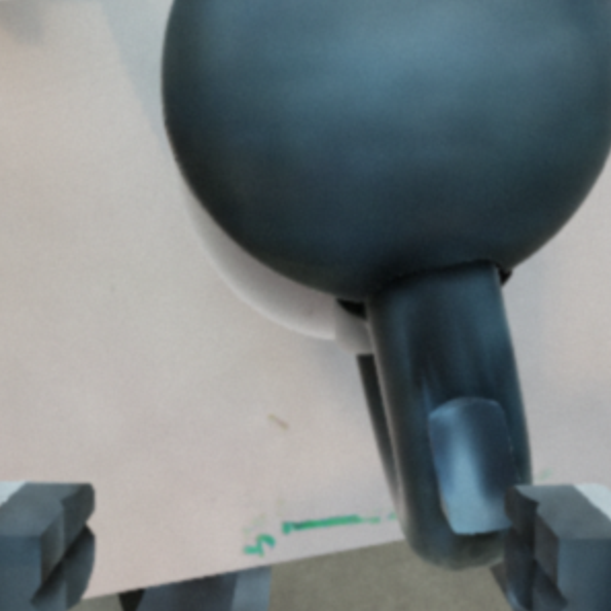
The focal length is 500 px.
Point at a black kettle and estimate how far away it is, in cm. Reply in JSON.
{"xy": [330, 99], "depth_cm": 10.5}
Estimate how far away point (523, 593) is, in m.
0.078
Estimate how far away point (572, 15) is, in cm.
11.0
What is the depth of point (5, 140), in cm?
32.6
